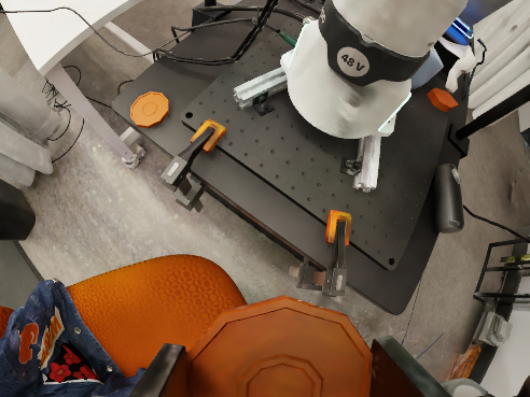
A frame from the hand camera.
How far left or right should I steer the arm to line up with the black rounded cylinder at <444, 202>? 28.9 centimeters to the right.
Distance from the jaw tips to the black rounded cylinder at <444, 202> along the approach axis? 24.8 centimeters.
